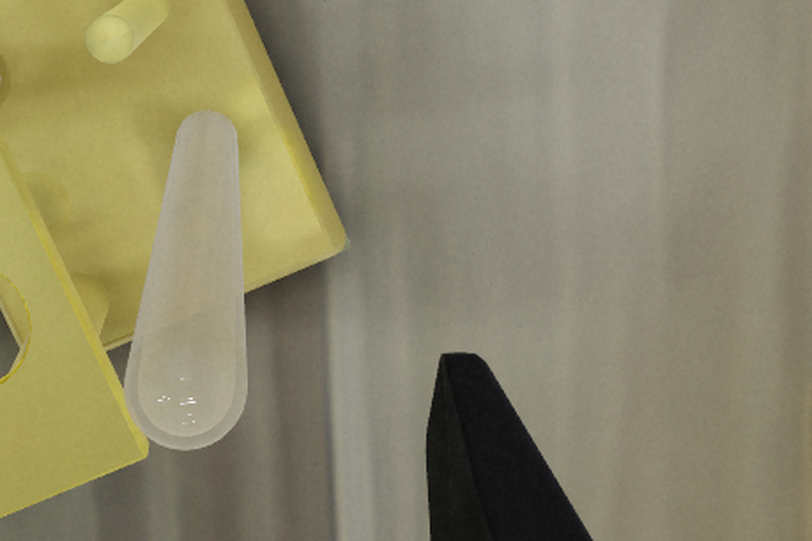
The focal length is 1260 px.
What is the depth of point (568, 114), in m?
0.290
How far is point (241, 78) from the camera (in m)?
0.278
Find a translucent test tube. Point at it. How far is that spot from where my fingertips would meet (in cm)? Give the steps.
Where the fingertips would meet: pixel (199, 391), depth: about 10.7 cm
Translucent test tube: pixel (193, 285), depth: about 15.3 cm
Forward = object depth - fingertip depth = 15.3 - 10.7 = 4.6 cm
Right of the fingertips: about -0.2 cm
Down from the fingertips: about -0.3 cm
Total distance = sqrt(forward^2 + right^2 + down^2) = sqrt(4.6^2 + (-0.2)^2 + (-0.3)^2) = 4.6 cm
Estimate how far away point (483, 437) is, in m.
0.091
